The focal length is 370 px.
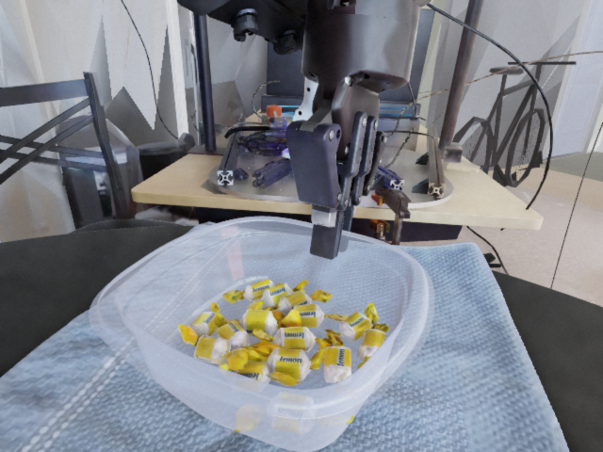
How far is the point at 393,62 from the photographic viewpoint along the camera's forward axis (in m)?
0.232

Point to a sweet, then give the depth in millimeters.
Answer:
[215, 348], 222 millimeters

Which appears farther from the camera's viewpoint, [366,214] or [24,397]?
[366,214]

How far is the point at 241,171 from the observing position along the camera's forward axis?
2.196 ft

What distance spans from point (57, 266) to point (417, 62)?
89.2 centimetres

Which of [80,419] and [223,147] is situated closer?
[80,419]

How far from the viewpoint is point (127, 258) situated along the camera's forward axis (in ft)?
1.310

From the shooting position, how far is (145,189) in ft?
2.120

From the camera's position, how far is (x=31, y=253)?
40.4cm

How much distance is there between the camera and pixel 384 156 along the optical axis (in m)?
0.889

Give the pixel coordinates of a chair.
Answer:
[51,88]

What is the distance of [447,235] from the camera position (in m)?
0.686

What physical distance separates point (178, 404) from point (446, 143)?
80.2 centimetres

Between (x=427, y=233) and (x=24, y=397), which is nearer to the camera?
(x=24, y=397)

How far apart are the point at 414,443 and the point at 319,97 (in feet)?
0.688

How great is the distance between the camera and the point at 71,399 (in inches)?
8.97

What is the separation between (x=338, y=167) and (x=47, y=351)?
23.8cm

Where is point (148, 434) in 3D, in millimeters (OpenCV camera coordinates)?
(-85, 116, 207)

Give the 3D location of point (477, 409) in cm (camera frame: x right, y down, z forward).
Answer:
(10.8, 11.2, 22.9)
